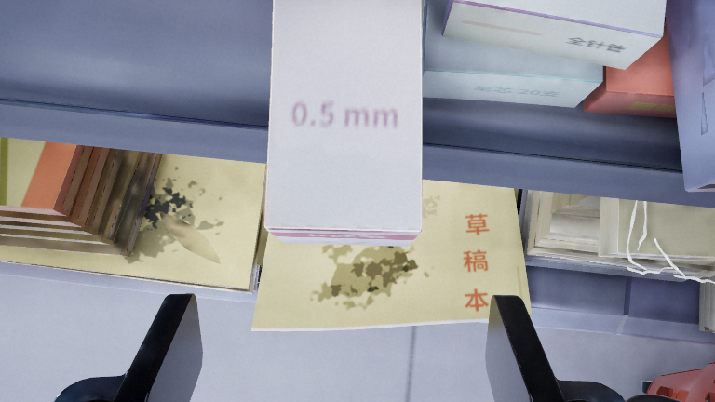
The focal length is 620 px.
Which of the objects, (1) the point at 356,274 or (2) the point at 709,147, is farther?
(1) the point at 356,274

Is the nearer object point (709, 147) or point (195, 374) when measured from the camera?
point (195, 374)

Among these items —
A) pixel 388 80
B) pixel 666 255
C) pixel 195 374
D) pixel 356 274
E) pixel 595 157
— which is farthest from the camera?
pixel 356 274

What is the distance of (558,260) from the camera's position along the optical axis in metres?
0.627

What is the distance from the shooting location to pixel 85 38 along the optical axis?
0.261 m

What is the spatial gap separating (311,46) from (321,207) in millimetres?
45

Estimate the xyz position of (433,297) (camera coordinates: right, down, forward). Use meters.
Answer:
(0.075, 0.096, 0.612)

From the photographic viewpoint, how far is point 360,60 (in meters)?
0.170

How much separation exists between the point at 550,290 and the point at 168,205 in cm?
41.0

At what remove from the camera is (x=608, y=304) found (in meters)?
0.656

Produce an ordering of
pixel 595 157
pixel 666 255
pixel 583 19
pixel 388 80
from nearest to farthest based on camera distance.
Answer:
pixel 388 80
pixel 583 19
pixel 595 157
pixel 666 255

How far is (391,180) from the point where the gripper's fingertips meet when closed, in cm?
3.6

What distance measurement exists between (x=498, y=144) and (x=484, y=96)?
0.021 metres

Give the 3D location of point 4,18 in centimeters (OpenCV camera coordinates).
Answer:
(-15.1, -7.8, 26.3)

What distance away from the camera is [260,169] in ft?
2.103

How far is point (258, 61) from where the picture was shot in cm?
25.9

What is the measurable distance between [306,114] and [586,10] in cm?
10.1

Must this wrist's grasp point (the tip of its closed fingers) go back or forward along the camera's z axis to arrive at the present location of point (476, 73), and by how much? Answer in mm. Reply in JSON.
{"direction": "forward", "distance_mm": 69}

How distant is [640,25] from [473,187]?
17.30 inches

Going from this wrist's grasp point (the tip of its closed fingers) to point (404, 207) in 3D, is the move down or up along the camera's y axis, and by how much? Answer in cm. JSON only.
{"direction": "up", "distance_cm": 2.5}

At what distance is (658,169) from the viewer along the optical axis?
9.80 inches

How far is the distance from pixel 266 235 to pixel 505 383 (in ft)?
1.694

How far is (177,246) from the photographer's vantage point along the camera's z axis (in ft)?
2.028

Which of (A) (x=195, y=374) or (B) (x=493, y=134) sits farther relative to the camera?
(B) (x=493, y=134)

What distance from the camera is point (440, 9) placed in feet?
0.751

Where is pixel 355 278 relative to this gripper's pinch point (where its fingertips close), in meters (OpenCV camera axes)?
(0.001, 0.050, 0.459)

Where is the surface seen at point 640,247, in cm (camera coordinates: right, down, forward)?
(19.1, 3.2, 41.6)
